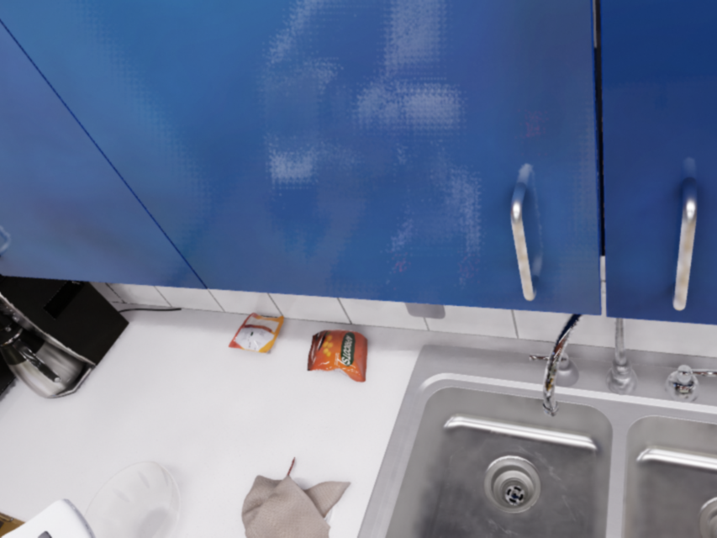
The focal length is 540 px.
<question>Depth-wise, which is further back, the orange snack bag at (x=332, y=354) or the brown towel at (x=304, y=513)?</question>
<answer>The orange snack bag</answer>
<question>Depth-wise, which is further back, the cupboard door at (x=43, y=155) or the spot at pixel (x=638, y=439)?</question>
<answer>The spot at pixel (x=638, y=439)</answer>
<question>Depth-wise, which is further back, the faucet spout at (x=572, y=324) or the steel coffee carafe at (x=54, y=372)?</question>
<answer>The steel coffee carafe</answer>
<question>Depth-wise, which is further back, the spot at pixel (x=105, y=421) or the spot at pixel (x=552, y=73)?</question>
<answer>The spot at pixel (x=105, y=421)</answer>
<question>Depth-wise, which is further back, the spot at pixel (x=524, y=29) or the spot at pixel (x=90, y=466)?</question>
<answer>The spot at pixel (x=90, y=466)</answer>
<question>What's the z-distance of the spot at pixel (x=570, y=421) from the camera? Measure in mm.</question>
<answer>1076 mm</answer>
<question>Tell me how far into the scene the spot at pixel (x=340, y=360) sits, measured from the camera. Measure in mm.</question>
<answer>1220 mm</answer>
